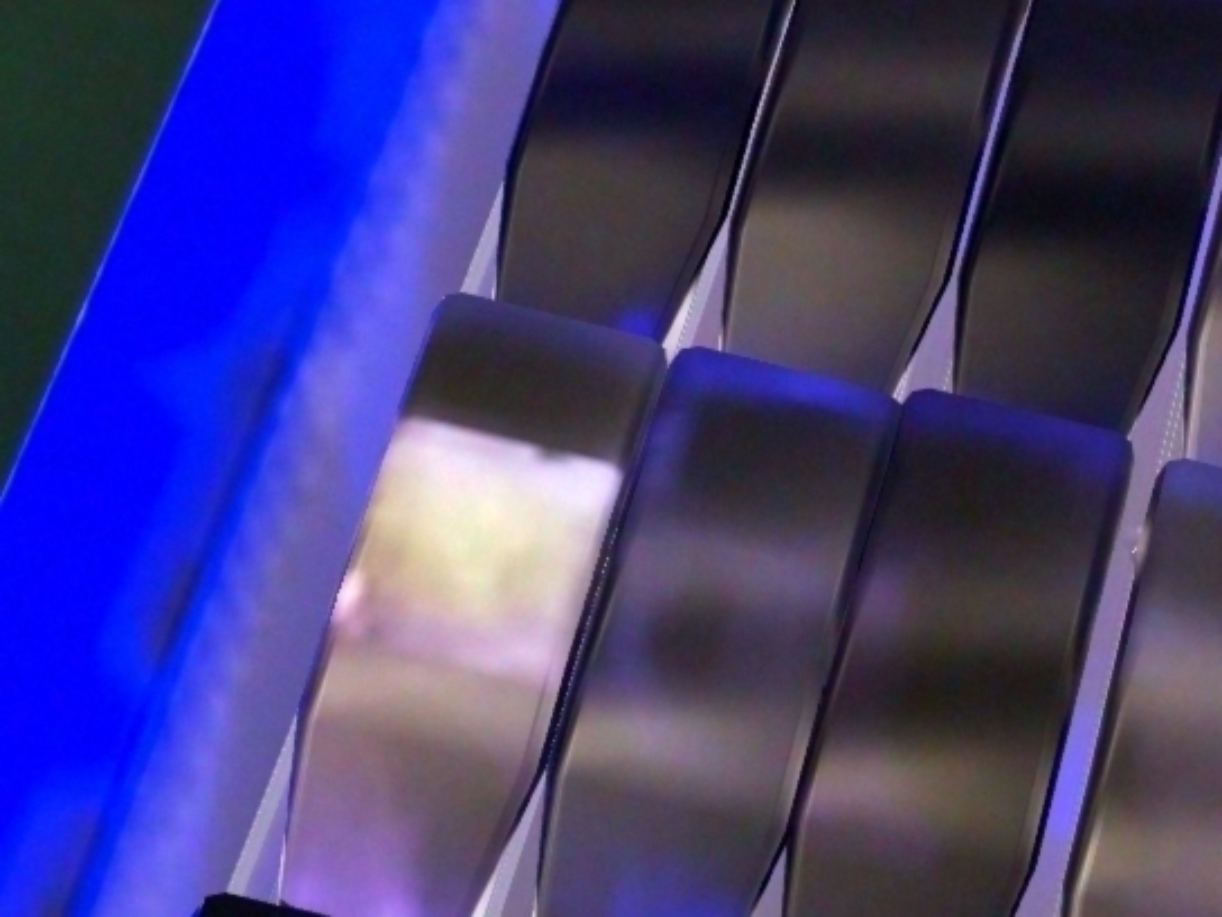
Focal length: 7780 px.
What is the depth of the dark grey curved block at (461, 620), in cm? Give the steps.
Actual size ≈ 2.0 cm
Endpoints: (337, 582), (577, 656)
Size in pixels = √((577 - 337)² + (656 - 582)²) = 251 px
Depth = focal length · actual size / size in pixels = 7780 · 2.0 / 251 = 62.0 cm
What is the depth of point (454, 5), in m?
0.714
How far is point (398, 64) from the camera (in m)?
0.694
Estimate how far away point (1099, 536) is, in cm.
65.3
